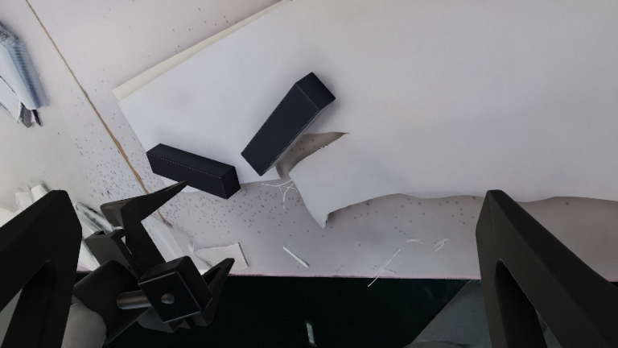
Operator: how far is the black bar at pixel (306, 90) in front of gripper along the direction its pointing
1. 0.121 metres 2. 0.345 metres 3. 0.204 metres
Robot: 2
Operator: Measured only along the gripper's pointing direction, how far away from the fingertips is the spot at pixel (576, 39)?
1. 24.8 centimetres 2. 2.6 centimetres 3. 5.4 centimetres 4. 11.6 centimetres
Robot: 1
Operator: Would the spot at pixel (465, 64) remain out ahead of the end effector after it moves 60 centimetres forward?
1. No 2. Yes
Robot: 1
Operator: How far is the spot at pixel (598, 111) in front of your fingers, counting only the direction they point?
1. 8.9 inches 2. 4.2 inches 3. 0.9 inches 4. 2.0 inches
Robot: 1
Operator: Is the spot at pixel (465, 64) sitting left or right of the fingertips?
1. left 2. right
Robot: 2
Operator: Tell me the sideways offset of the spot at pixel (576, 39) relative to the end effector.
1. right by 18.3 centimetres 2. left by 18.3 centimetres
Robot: 1
